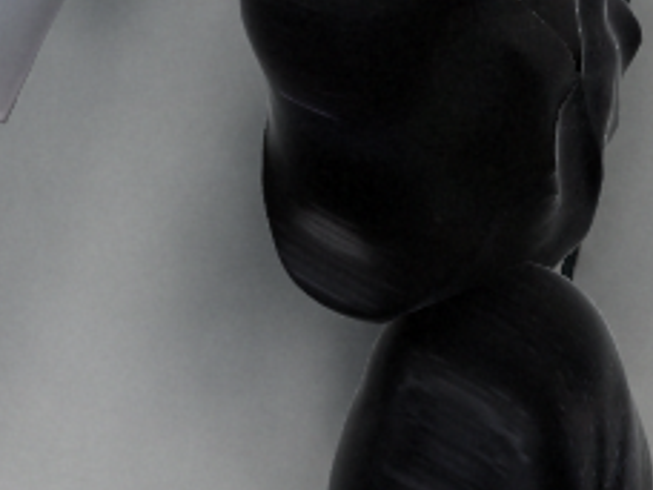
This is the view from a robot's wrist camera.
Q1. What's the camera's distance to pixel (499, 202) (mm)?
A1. 137 millimetres

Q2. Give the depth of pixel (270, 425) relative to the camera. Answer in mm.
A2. 216 millimetres

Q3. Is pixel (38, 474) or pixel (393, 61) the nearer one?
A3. pixel (393, 61)

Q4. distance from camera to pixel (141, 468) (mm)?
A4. 223 millimetres

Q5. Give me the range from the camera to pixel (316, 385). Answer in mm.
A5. 214 millimetres

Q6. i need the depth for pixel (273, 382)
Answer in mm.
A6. 217 millimetres

